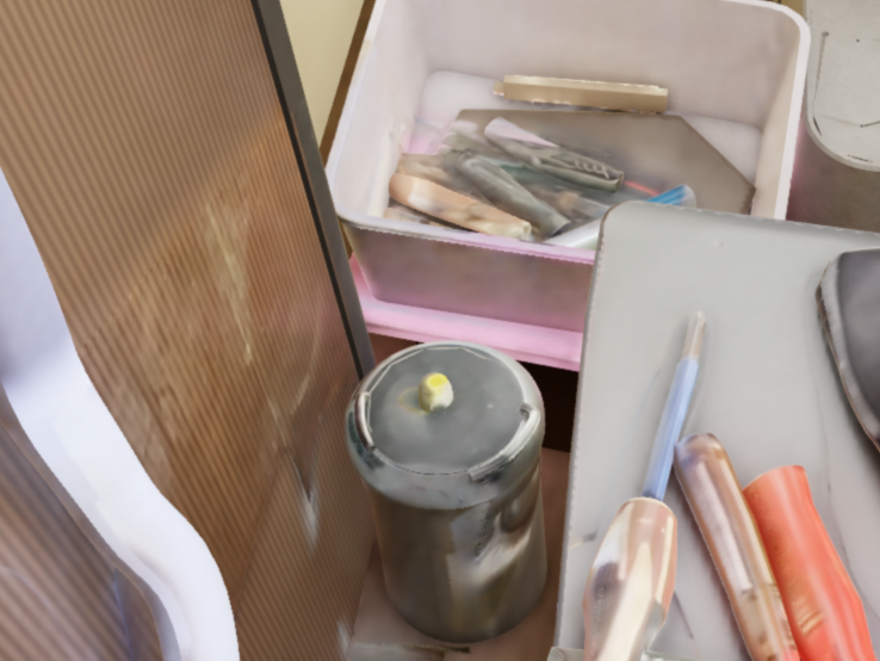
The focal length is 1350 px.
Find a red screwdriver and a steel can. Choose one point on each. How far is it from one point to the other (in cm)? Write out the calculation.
Red screwdriver: at (822, 636), depth ≈ 47.7 cm
Steel can: at (435, 533), depth ≈ 85.5 cm
Gap across the image ≈ 18.8 cm
Depth gap = 85.5 - 47.7 = 37.8 cm
Total distance = sqrt(gap across the image^2 + depth gap^2) = sqrt(18.8^2 + 37.8^2) = 42.2 cm
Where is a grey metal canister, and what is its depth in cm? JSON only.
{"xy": [444, 436], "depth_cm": 82.5}
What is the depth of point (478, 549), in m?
0.88
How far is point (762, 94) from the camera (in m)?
1.05
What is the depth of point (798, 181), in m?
1.01
